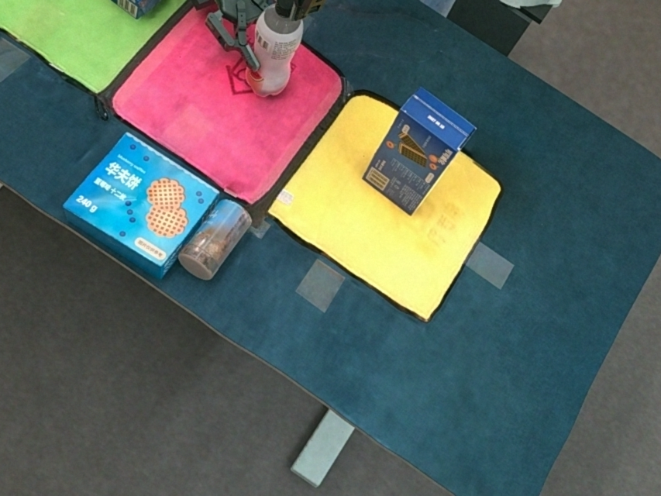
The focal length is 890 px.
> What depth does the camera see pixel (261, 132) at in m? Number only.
1.41
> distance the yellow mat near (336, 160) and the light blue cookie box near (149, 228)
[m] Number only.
0.33
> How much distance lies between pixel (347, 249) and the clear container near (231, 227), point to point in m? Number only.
0.19
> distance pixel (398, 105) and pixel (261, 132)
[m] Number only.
0.24
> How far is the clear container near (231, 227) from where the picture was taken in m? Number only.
1.28
